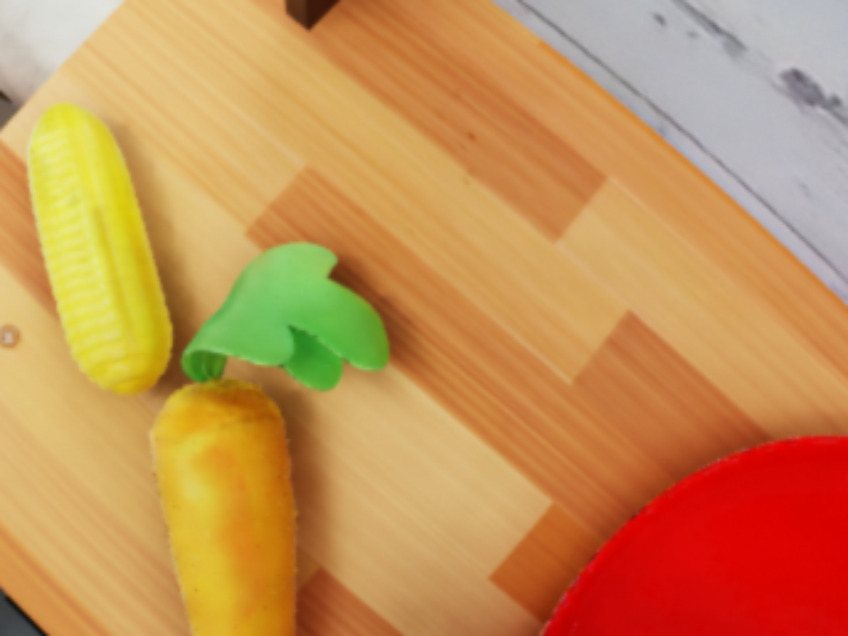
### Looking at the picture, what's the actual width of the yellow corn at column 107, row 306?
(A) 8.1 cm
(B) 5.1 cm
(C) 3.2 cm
(C)

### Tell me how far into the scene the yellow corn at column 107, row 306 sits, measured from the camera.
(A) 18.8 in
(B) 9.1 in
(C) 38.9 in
(B)

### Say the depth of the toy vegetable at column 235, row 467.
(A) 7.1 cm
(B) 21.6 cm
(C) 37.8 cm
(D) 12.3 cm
(B)

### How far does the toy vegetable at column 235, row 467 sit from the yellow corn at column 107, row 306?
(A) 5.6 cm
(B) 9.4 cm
(A)

